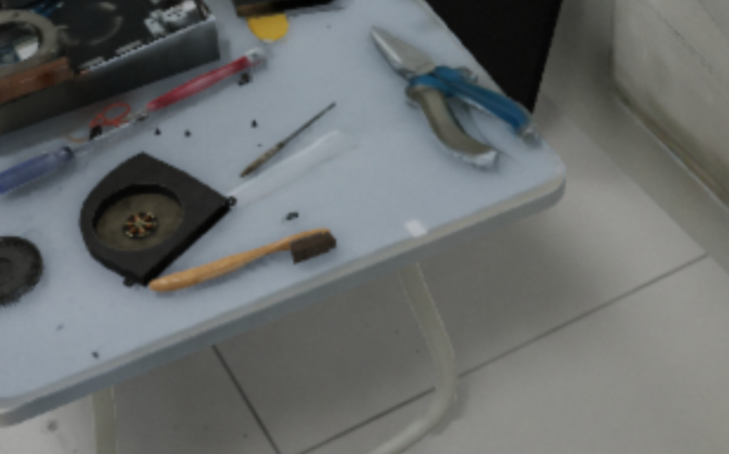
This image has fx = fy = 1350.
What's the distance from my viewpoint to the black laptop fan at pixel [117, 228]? 0.883 m
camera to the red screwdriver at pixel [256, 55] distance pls 0.979 m
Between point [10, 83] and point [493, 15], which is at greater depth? Point [493, 15]
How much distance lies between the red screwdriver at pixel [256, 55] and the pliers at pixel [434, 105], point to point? 0.143 m
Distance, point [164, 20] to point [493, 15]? 0.372 m
